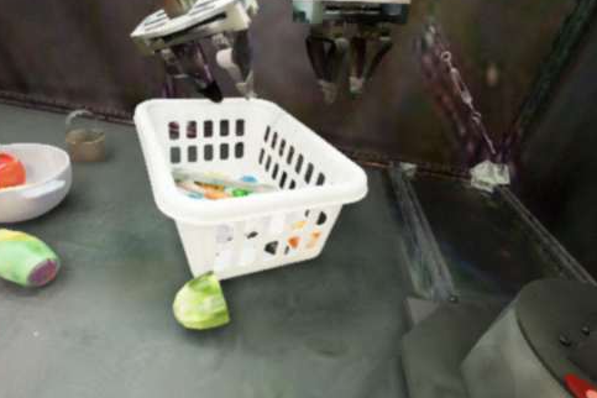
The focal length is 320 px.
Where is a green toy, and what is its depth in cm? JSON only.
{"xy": [205, 299], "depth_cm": 26.6}
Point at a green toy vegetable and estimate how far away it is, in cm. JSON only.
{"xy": [17, 255], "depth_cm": 28.5}
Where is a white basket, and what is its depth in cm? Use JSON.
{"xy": [297, 202], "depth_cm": 27.1}
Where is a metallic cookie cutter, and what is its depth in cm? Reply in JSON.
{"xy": [90, 151], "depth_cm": 49.3}
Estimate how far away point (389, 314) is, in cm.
31.6
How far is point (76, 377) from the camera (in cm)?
23.6
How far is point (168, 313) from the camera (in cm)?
29.0
